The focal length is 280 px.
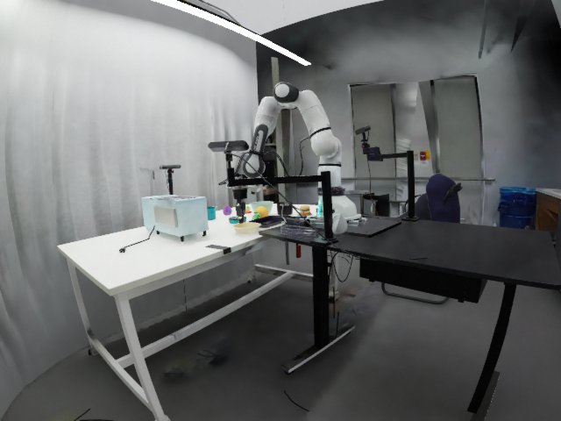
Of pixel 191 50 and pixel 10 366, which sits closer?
pixel 10 366

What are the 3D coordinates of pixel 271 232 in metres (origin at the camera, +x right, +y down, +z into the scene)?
(-0.041, 0.100, 1.266)

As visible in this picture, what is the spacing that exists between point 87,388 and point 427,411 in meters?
1.79

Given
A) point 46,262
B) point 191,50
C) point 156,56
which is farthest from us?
point 191,50

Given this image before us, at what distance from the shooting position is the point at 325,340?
4.980 feet

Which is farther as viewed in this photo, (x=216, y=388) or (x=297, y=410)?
(x=216, y=388)

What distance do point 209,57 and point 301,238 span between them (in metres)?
2.13

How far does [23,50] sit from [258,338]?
241.6 centimetres

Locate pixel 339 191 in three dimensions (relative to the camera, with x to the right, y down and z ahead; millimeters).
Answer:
(271, -86, 1273)

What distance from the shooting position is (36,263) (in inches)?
47.89

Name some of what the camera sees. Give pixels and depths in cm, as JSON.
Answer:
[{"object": "light blue toaster oven", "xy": [195, 212], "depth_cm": 135.1}]

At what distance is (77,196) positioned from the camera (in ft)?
4.92

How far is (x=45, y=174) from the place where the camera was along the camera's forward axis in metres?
1.29

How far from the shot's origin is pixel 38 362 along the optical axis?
109.7cm

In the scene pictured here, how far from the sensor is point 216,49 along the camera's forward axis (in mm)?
2434

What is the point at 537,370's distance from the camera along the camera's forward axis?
0.93 metres

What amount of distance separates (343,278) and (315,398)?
1626 millimetres

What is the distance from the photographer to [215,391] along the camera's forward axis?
4.086 ft
